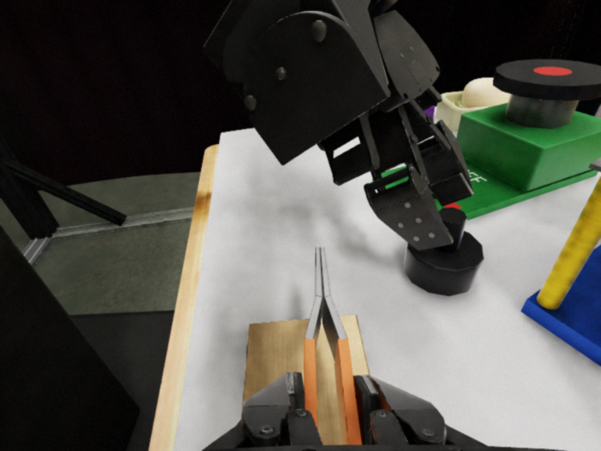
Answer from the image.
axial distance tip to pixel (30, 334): 21.6 centimetres.
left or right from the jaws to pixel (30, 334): Left.
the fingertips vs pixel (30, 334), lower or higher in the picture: Lower.
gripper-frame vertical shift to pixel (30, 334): Down by 1.6 centimetres.
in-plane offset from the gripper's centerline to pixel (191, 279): Left by 12.1 centimetres and up by 4.2 centimetres.
